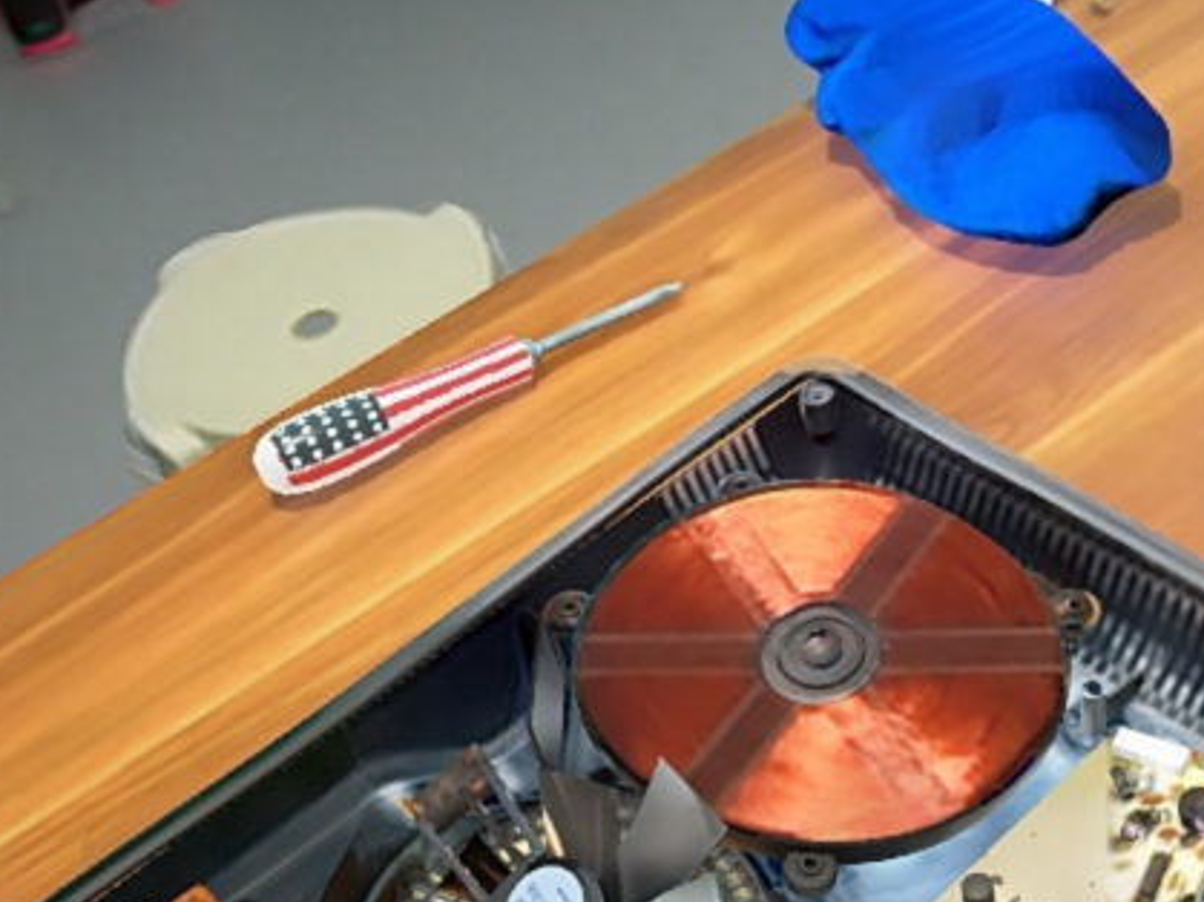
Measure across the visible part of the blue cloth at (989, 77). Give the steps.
Actual span ≈ 10.9 cm
Opposite edges: (888, 188), (1054, 8)
Span in pixels = sqrt((1054 - 888)^2 + (188 - 8)^2) = 245 px
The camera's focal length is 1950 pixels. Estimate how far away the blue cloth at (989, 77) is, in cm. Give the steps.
Depth = focal length * actual span / span in pixels = 1950 * 10.9 / 245 = 86.8 cm
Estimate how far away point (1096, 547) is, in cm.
65.4
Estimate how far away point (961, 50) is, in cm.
88.8
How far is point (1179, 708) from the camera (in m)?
0.635
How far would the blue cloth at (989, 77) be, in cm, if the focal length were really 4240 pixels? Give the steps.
Depth = focal length * actual span / span in pixels = 4240 * 10.9 / 245 = 188.6 cm
